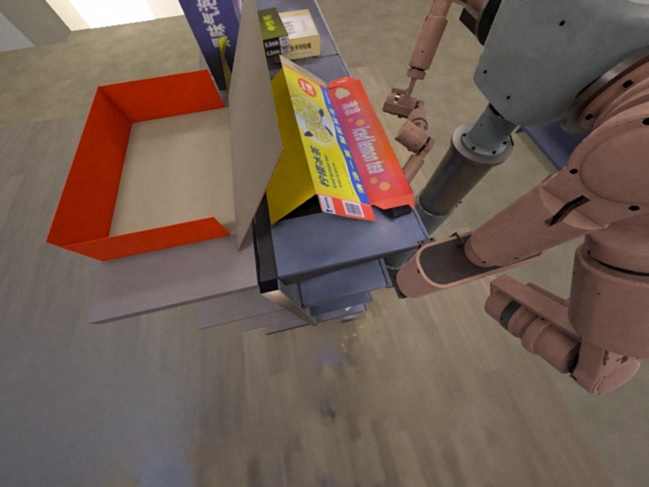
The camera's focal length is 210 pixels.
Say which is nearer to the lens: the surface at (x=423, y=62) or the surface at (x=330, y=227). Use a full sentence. Of the surface at (x=423, y=62) and the surface at (x=330, y=227), the shallower in depth is the surface at (x=330, y=227).
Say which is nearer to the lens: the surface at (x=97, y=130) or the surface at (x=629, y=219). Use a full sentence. Of the surface at (x=97, y=130) and the surface at (x=629, y=219), the shallower in depth is the surface at (x=629, y=219).
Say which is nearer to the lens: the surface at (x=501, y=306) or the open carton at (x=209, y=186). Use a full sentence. Of the surface at (x=501, y=306) and the open carton at (x=209, y=186), the shallower in depth is the surface at (x=501, y=306).
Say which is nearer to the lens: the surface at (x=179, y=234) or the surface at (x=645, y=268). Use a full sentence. Of the surface at (x=179, y=234) and the surface at (x=645, y=268), the shallower in depth is the surface at (x=645, y=268).
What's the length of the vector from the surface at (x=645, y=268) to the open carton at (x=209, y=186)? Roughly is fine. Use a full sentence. The surface at (x=645, y=268) and the open carton at (x=209, y=186) are 61 cm apart.
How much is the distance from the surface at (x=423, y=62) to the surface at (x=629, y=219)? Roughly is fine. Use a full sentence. The Euclidean distance from the surface at (x=423, y=62) to the surface at (x=629, y=219) measures 81 cm.
